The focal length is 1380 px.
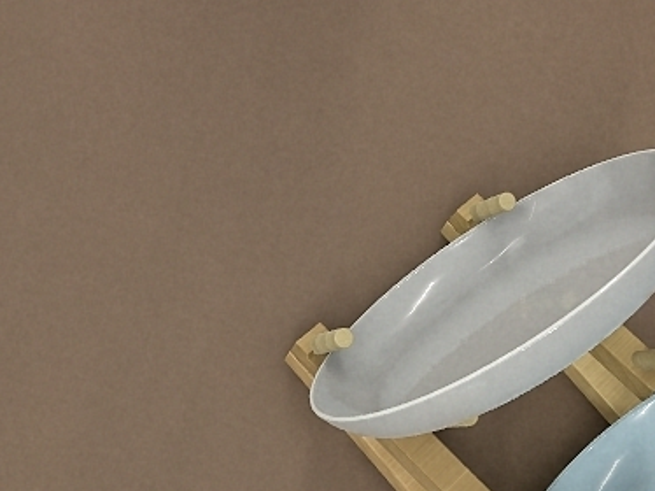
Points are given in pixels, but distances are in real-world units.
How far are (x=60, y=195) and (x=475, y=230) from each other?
0.623ft

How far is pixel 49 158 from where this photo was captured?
0.64m

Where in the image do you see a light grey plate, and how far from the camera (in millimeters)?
(624, 213), 592 millimeters

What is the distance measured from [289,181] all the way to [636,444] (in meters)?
0.20

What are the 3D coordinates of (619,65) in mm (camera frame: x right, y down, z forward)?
(156, -96, 726)

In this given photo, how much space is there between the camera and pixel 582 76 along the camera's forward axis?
71.9 cm

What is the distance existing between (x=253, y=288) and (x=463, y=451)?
0.401 feet

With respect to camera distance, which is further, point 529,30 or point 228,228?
point 529,30

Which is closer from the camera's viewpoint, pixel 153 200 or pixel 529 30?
pixel 153 200

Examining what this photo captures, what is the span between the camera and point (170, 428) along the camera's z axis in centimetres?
61.3

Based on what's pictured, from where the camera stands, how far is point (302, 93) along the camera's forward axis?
0.68 meters

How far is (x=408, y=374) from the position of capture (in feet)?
1.91

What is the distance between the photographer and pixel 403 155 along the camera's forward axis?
2.235 ft

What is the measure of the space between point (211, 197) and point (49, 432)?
0.424 feet

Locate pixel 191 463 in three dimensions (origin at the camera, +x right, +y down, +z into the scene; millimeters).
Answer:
(-58, 94, 610)

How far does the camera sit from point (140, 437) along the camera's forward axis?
609 millimetres

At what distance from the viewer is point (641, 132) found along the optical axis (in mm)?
715
